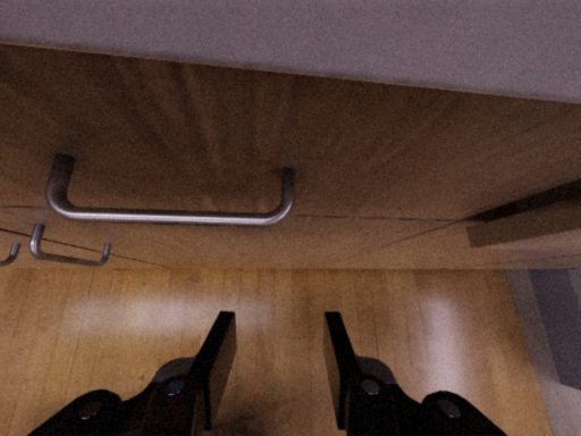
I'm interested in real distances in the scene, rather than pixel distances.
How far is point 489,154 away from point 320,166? Best guess: 7.7 cm.
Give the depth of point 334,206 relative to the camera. About 17.3 cm from the camera.
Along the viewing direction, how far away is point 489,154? Point 489,154 sits about 10.7 cm away.
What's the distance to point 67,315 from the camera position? Its depth is about 71.0 cm.
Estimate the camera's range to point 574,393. 83.6 cm.
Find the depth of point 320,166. Depth: 11.6 cm.
